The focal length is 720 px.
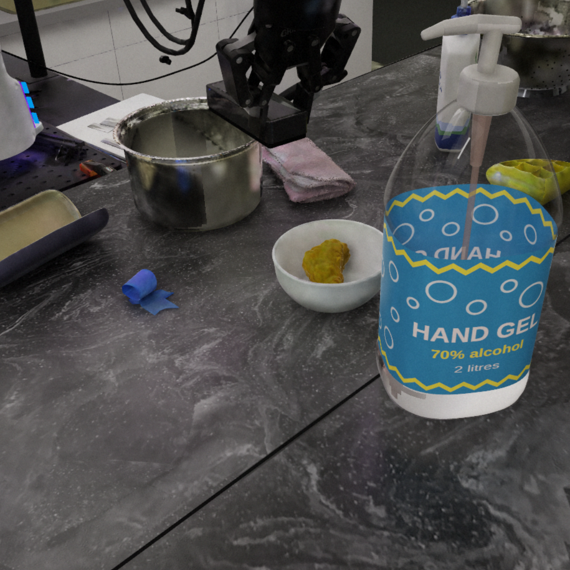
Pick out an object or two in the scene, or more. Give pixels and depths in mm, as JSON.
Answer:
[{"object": "hand sanitizer bottle", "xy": [442, 220], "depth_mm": 463}, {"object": "pink cloth", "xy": [301, 168], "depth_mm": 876}, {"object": "metal pot", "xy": [197, 147], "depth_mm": 914}]

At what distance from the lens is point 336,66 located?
669 mm

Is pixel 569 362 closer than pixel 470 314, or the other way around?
pixel 470 314

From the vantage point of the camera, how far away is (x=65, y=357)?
0.65m

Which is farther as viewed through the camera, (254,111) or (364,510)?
(254,111)

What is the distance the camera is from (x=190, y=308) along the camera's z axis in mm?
703

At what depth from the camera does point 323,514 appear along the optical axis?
0.51 metres

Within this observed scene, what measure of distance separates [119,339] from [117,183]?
0.32 meters

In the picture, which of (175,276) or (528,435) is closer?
(528,435)

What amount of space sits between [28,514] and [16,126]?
27.49 inches

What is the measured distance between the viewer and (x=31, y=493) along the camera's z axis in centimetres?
53.0

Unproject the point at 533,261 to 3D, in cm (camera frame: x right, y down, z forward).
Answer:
(16.8, -1.6, 48.5)

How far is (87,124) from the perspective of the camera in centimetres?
124.2

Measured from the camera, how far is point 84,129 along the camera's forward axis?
4.018 ft

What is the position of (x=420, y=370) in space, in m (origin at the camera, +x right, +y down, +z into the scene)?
(0.101, 0.063, 0.538)

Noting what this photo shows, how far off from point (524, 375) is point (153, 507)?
0.968 ft

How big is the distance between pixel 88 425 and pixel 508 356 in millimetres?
332

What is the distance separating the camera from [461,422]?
0.57m
